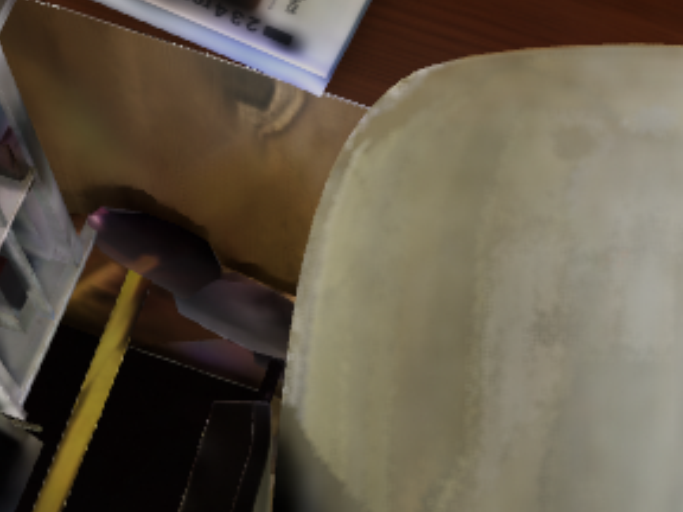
how far away is the surface at <302, 344> from the surface at <620, 141>
In inches, please.
1.6in
What's the z-distance of the surface at <449, 167> from the camera (inches)?
5.0in
Judging by depth only, is the surface at <620, 141> nearer to the viewer than the surface at <302, 344>?
yes
Checking: how far is the surface at <364, 356> from my camera right now (inches)?
5.1in
Of the surface at <567, 290> and the surface at <489, 46>, which sits deeper in the scene?
the surface at <489, 46>
What depth does the camera see the surface at <458, 361> at (inches)?
4.7in
distance from the surface at <489, 46> to the surface at <458, 361> (inches)?
12.2in
